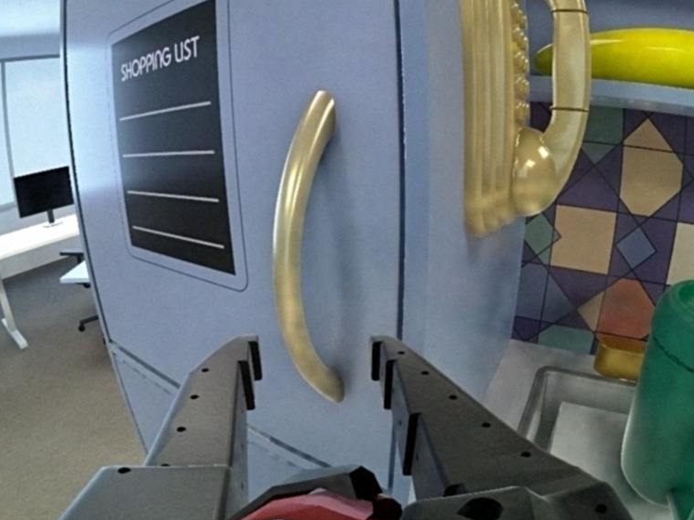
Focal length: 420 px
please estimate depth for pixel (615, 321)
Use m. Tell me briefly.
The camera depth at pixel (615, 321) is 0.301 m.
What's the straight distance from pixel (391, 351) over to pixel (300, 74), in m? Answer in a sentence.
A string stretched from pixel (391, 351) to pixel (300, 74) would measure 0.100 m.
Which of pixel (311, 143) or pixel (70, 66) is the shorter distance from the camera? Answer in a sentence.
For pixel (311, 143) versus pixel (70, 66), closer to the camera is pixel (311, 143).
